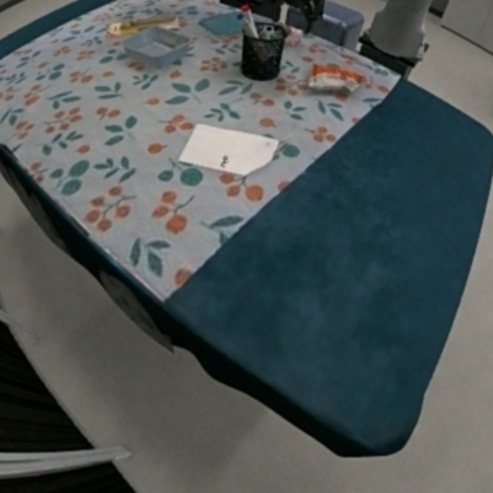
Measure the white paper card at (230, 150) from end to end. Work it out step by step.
Physical span ≈ 14.0 cm
Edges: (186, 142), (271, 159)
Apparent span = √((271 - 186)² + (159 - 142)²) = 87 px
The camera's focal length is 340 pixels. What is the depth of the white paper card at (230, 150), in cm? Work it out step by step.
Distance = focal length · physical span / apparent span = 340 · 14.0 / 87 = 54.7 cm
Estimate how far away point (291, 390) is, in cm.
35.5
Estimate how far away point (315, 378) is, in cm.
36.6
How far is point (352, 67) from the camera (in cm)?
74.0
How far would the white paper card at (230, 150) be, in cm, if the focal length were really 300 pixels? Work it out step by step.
Distance = focal length · physical span / apparent span = 300 · 14.0 / 87 = 48.3 cm
